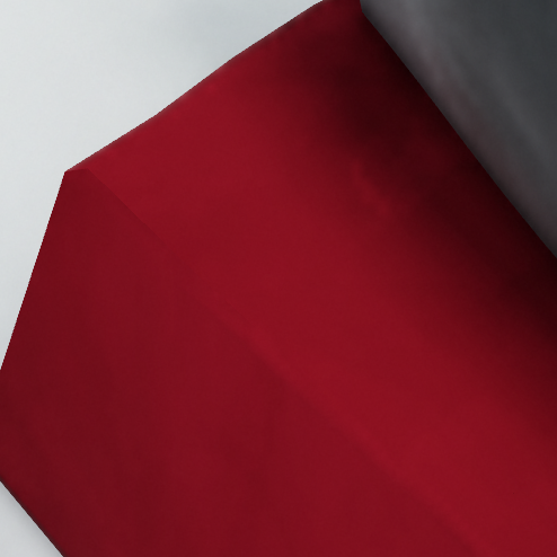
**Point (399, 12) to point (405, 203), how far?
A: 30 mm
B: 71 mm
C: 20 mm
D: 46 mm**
D

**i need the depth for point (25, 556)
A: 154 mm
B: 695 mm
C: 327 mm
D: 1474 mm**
B

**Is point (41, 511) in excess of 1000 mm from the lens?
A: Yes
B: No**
B

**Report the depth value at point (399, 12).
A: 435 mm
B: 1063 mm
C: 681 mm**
C

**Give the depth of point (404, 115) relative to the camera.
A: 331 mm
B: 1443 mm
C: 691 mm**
C

